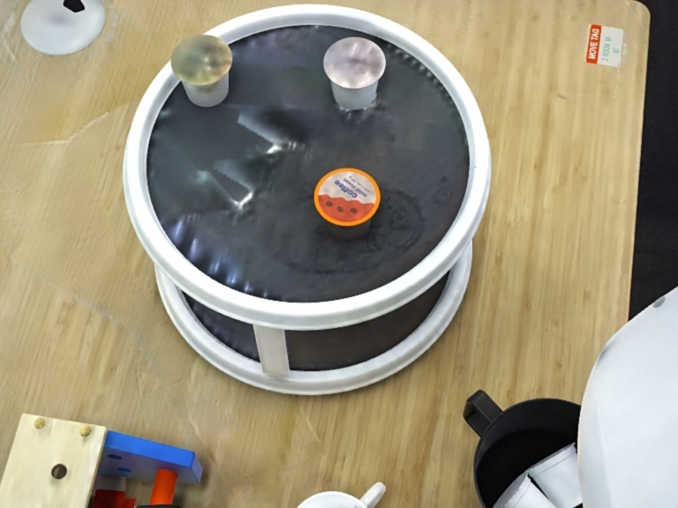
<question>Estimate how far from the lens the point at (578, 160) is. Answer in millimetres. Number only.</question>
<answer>1083</answer>
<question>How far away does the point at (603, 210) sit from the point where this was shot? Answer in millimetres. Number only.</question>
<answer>1058</answer>
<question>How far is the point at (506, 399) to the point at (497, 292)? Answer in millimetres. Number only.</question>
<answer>107</answer>
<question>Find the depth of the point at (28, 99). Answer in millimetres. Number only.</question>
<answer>1120</answer>
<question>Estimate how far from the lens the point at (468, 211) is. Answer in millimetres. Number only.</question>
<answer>845</answer>
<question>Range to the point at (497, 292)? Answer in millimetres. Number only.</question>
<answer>1020</answer>
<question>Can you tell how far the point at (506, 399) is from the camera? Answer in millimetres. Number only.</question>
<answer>974</answer>
